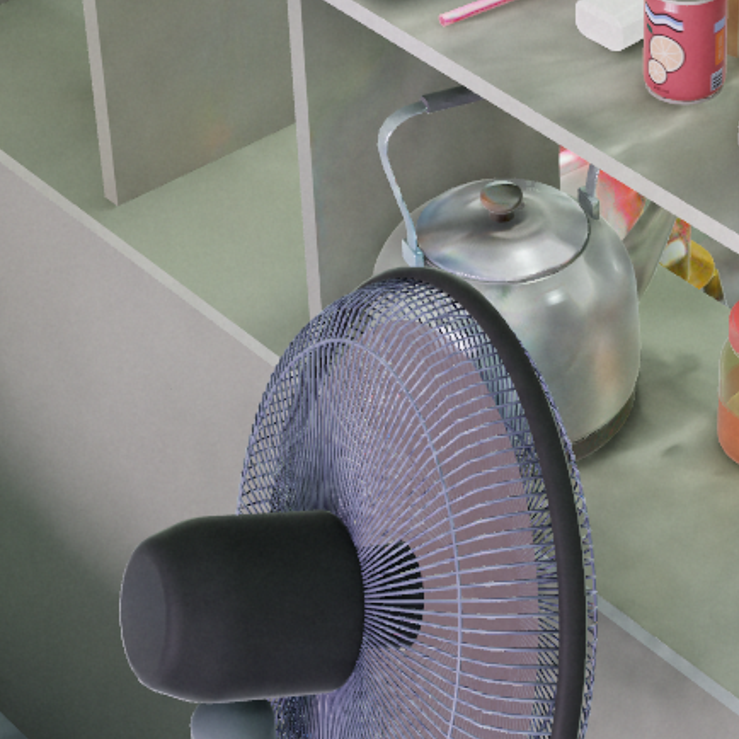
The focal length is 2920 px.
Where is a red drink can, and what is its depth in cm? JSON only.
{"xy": [698, 34], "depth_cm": 217.3}
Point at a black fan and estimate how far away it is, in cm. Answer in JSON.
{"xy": [206, 635], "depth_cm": 198.7}
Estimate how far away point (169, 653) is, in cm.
198.7
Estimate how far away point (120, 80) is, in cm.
271.4
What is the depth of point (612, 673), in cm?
236.1
